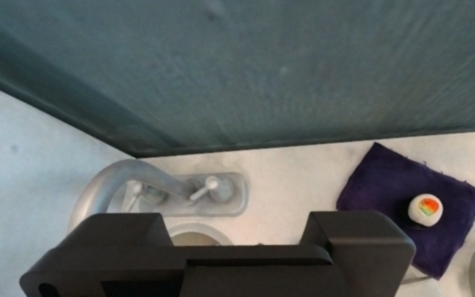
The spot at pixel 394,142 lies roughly 24 centimeters from the fingertips.
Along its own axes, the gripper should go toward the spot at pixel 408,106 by 18 centimeters right and 9 centimeters up.
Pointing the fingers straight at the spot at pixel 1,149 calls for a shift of 22 centimeters left and 6 centimeters up.
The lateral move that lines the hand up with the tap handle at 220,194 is 2 centimeters left.
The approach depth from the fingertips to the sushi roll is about 4 centimeters.
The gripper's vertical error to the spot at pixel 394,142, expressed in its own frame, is 4 centimeters up.
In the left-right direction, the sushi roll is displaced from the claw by 18 centimeters right.
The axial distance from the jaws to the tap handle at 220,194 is 9 centimeters.
